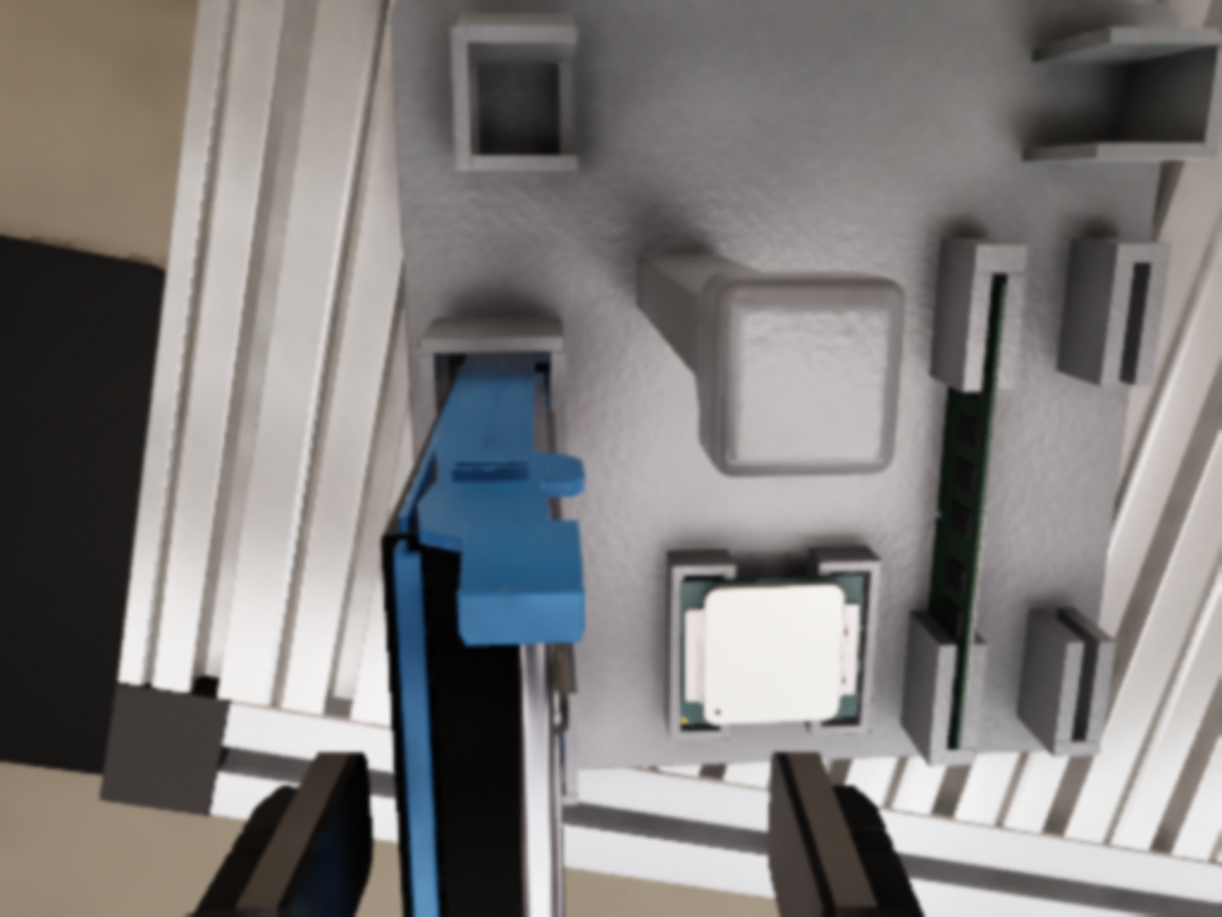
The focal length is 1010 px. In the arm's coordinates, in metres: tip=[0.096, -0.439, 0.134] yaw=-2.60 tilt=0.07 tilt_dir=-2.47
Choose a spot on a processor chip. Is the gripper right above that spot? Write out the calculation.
Processor chip: pixel (810, 669)
Spot straight below the gripper: (554, 521)
Error right in the picture ≈ 0.073 m
Error up in the picture ≈ -0.040 m
Picture right, in the arm's axes = (cos(yaw), sin(yaw)) = (cos(-2.60), sin(-2.60)) = (-0.857, -0.516)
Picture up, in the arm's axes = (-sin(yaw), cos(yaw)) = (0.516, -0.857)
Move = error right · picture right + error up · picture up = 0.073 · (-0.857, -0.516) + (-0.040) · (0.516, -0.857) = (-0.083, -0.003) m
Goal = tip + move = (0.096, -0.439) + (-0.083, -0.003) = (0.013, -0.442) m
Distance to move = √((-0.083)² + (-0.003)²) = 0.083 m
Lined up (within 0.02 m)? 0.083 ≥ 0.02, so no
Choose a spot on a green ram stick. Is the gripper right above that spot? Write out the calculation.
Green ram stick: pixel (951, 552)
Spot straight below the gripper: (554, 521)
Error right in the picture ≈ 0.114 m
Error up in the picture ≈ -0.008 m
Picture right, in the arm's axes = (cos(yaw), sin(yaw)) = (cos(-2.60), sin(-2.60)) = (-0.857, -0.516)
Picture up, in the arm's axes = (-sin(yaw), cos(yaw)) = (0.516, -0.857)
Move = error right · picture right + error up · picture up = 0.114 · (-0.857, -0.516) + (-0.008) · (0.516, -0.857) = (-0.102, -0.052) m
Goal = tip + move = (0.096, -0.439) + (-0.102, -0.052) = (-0.006, -0.491) m
Distance to move = √((-0.102)² + (-0.052)²) = 0.114 m
Lined up (within 0.02 m)? 0.114 ≥ 0.02, so no
